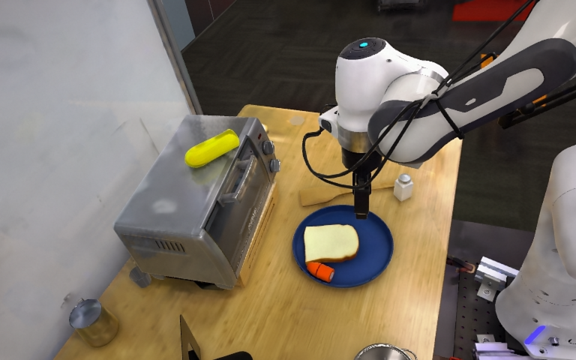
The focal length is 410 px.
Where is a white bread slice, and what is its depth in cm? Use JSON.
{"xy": [343, 240], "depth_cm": 99.4}
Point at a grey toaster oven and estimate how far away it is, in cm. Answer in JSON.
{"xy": [172, 222], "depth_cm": 80.2}
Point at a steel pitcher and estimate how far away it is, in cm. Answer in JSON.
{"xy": [91, 330], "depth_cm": 85.4}
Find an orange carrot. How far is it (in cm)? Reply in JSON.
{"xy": [320, 268], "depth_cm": 93.0}
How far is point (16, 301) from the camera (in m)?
0.824
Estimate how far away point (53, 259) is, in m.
0.894
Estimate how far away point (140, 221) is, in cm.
81.3
